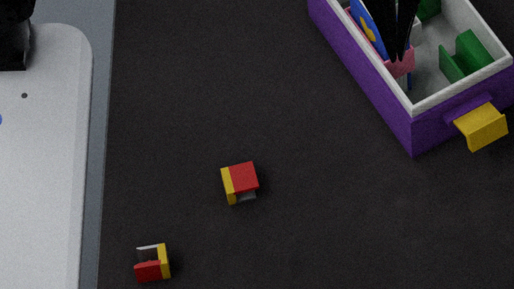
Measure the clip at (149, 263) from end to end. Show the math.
Actual span ≈ 2.9 cm
Endpoints: (134, 266), (168, 260)
Span in pixels = sqrt((168 - 134)^2 + (266 - 260)^2) = 35 px
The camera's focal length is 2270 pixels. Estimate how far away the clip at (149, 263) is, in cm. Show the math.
Distance from the camera = focal length * actual span / span in pixels = 2270 * 2.9 / 35 = 188.1 cm
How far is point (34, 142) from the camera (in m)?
1.95
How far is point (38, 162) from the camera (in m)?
1.94
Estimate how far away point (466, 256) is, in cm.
188.3
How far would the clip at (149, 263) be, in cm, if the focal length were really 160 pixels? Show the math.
Distance from the camera = focal length * actual span / span in pixels = 160 * 2.9 / 35 = 13.3 cm
